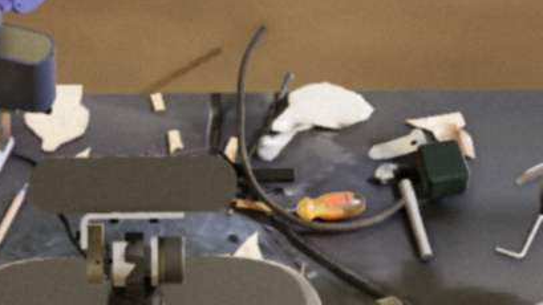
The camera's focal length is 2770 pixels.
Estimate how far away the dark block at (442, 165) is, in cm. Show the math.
Actual size ≈ 6.1 cm
Endpoints: (438, 141), (447, 195)
Size in pixels = √((447 - 438)² + (195 - 141)²) = 55 px
Depth = focal length × actual size / size in pixels = 2770 × 6.1 / 55 = 307.2 cm
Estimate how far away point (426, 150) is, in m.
3.042
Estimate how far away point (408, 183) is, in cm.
303.7
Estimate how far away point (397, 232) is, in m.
3.009
